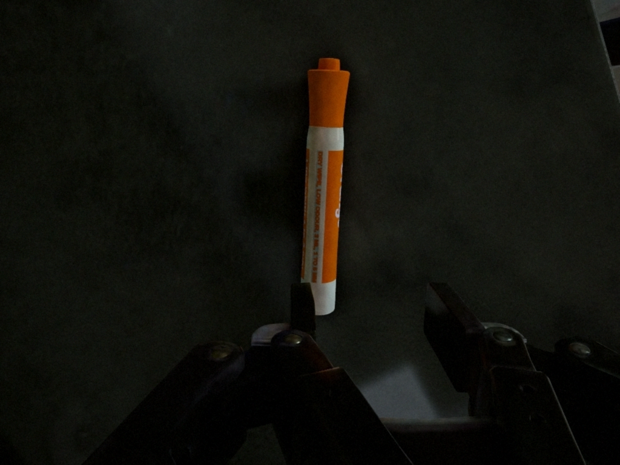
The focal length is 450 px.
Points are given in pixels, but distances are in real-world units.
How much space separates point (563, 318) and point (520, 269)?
0.136 ft

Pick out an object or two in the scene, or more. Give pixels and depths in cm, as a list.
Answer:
- orange marker [324,207]: 21.0 cm

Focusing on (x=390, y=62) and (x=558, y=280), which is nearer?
(x=390, y=62)

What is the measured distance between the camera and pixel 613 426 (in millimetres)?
116

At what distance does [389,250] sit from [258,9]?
0.429 feet

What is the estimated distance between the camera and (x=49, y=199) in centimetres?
22.0

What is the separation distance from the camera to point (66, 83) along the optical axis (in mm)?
205

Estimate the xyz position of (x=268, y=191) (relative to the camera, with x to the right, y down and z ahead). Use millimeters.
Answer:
(-20, -20, 225)

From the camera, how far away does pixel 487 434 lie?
0.304ft

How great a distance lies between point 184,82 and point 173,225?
69 millimetres

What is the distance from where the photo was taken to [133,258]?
230mm

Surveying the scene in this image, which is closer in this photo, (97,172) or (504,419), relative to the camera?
(504,419)

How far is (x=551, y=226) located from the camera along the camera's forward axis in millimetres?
239

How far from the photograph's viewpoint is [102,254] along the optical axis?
229 mm

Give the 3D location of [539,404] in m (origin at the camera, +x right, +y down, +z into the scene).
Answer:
(0.046, 0.034, 0.091)

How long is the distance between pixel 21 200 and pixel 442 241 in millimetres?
210

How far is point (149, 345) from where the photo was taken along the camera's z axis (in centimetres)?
24.5

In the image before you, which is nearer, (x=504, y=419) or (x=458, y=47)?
(x=504, y=419)
